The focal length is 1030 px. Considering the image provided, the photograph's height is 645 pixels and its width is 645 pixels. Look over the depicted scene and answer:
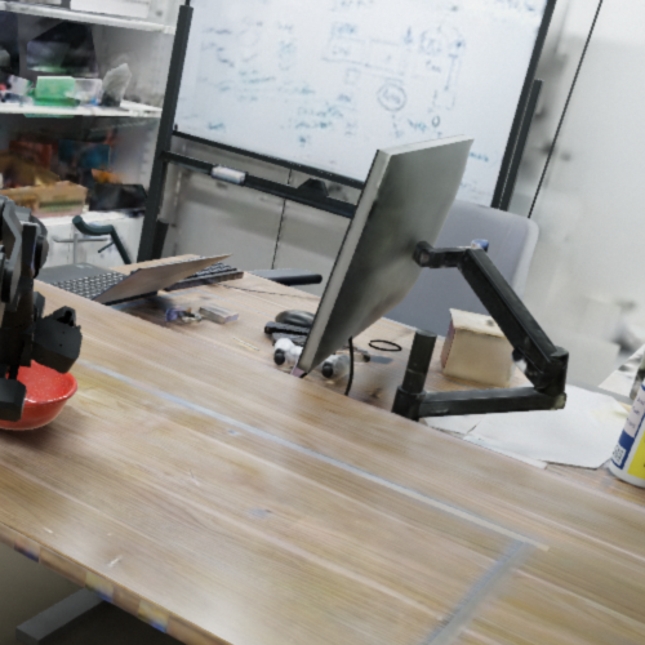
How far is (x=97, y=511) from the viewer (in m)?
1.141

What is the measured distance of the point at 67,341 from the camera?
1170mm

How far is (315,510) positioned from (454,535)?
0.175 m

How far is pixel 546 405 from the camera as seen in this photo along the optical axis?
1748 mm

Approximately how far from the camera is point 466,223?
2.870 m

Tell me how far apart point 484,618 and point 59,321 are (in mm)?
581

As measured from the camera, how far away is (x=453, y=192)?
210.1cm

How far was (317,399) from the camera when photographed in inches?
64.65

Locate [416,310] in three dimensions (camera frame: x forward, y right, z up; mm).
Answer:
(2935, 258, 31)

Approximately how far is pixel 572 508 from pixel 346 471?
31.4 cm

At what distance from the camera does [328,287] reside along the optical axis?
1693 millimetres

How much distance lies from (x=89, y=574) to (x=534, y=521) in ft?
2.037

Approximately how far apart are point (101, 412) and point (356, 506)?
1.265 feet

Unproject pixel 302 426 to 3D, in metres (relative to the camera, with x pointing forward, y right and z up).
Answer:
(1.519, -0.030, -0.154)

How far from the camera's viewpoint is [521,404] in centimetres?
173.6

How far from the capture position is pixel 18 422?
50.13 inches

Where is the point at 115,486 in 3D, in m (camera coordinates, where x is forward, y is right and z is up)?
(1.208, -0.248, -0.197)
